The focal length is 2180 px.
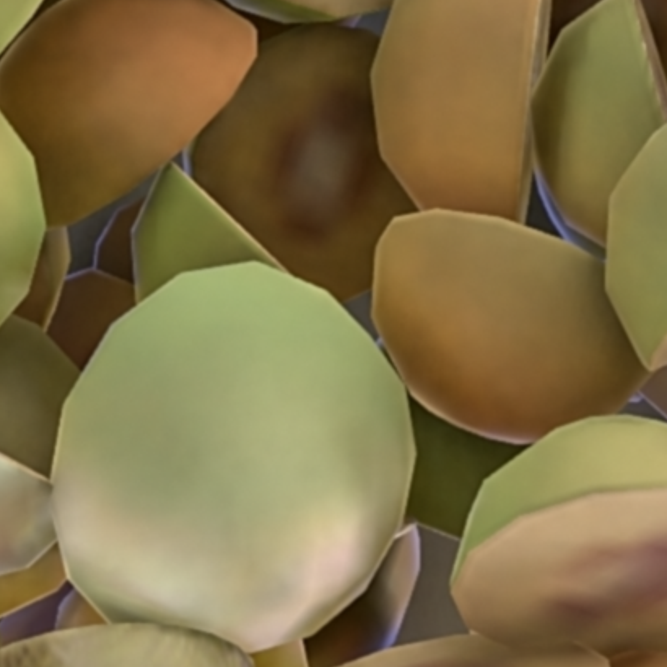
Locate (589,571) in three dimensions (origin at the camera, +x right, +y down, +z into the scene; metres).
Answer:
(0.040, 0.037, 0.344)

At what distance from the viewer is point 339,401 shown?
1.120 feet

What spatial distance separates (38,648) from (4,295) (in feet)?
0.199

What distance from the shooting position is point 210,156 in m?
0.419

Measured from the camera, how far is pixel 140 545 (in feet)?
1.104

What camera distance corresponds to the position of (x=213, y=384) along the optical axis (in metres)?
0.335

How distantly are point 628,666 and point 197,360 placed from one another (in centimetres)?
8.7

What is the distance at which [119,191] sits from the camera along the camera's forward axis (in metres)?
0.382

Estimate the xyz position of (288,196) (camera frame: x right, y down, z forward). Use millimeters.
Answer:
(-9, -27, 430)

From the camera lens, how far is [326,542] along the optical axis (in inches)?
13.46

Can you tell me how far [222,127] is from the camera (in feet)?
1.376

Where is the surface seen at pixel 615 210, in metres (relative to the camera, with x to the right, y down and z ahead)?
(0.045, -0.020, 0.358)

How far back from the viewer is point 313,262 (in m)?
0.435

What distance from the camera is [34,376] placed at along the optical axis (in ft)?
1.286

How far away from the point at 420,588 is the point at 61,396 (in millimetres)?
126
